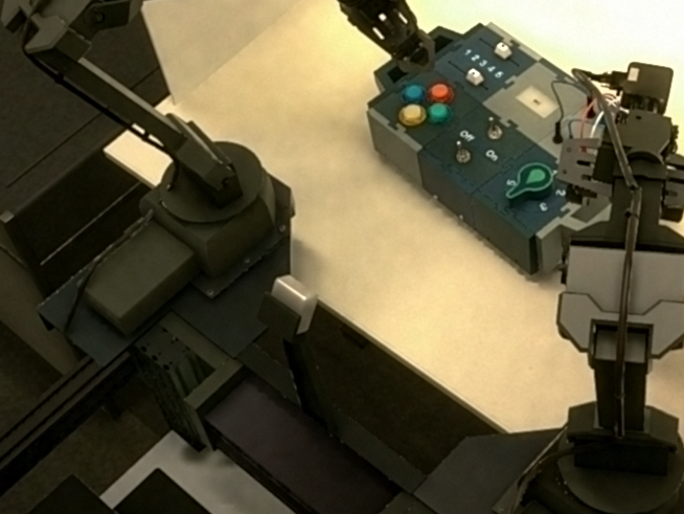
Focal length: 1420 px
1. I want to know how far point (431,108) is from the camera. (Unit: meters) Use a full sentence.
From where the picture was taken, point (431,108) is about 1.80 m away.
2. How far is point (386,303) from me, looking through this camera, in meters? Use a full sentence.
Point (386,303) sits 1.75 m from the camera.
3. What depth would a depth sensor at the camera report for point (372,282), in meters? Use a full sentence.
From the viewpoint of this photo, point (372,282) is 1.77 m away.
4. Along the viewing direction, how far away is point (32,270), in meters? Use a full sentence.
Point (32,270) appears at a camera distance of 2.22 m.
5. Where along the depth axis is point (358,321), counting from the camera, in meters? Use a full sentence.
The distance from the camera to point (358,321) comes out to 1.74 m.
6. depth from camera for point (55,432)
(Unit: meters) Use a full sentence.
Relative to the camera, point (55,432) sits at a depth of 1.60 m.
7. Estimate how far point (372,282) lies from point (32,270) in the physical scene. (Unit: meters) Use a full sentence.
The actual distance between point (32,270) and point (372,282) is close to 0.69 m.
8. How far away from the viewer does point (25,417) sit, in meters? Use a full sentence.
The camera sees point (25,417) at a depth of 1.60 m.
